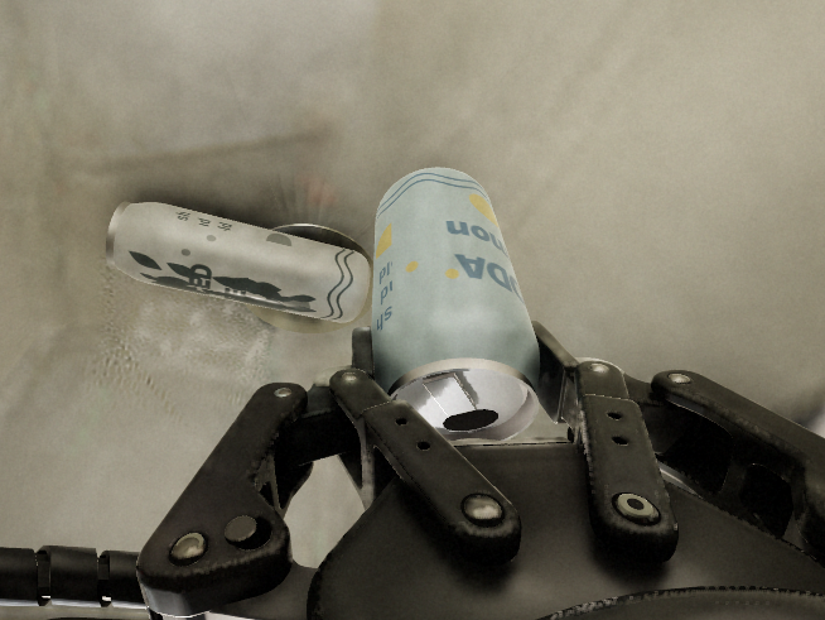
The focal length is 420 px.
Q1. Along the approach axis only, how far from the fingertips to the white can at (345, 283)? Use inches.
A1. 4.0

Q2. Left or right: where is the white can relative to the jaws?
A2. left

